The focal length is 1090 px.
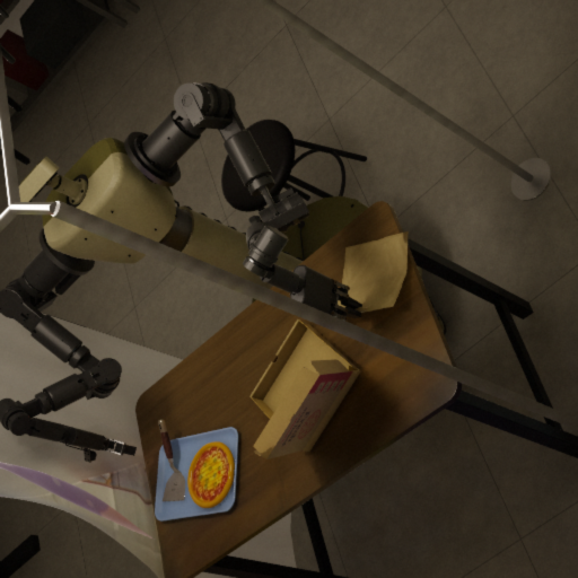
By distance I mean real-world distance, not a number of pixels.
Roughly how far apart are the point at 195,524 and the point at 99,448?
323 millimetres

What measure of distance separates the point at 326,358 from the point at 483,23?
158.1 centimetres

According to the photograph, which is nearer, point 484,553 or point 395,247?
point 395,247

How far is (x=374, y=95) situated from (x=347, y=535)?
1.590m

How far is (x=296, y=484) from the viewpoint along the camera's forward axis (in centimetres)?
267.1

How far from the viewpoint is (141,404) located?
3195 mm

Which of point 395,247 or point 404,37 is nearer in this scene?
point 395,247

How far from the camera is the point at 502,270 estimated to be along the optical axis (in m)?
3.359

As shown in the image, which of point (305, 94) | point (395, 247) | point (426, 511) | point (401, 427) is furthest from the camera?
point (305, 94)

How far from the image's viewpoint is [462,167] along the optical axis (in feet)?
11.810

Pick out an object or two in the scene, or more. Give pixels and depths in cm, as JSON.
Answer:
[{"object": "brown paper liner", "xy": [375, 262], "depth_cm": 270.0}, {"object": "brown cardboard pizza box", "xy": [316, 376], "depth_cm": 238.5}, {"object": "silver spatula", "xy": [177, 493], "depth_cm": 295.7}, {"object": "blue tray", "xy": [184, 454], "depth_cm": 299.1}]

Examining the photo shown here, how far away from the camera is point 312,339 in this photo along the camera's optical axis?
278.0cm

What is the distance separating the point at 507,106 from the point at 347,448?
4.836ft

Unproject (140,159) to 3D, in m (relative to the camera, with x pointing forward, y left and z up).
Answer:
(2.669, 0.363, 0.316)

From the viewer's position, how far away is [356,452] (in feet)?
8.427

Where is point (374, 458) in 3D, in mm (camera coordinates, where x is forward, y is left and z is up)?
(3491, -273, -543)

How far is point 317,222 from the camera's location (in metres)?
3.482

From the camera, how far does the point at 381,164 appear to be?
387.1 cm
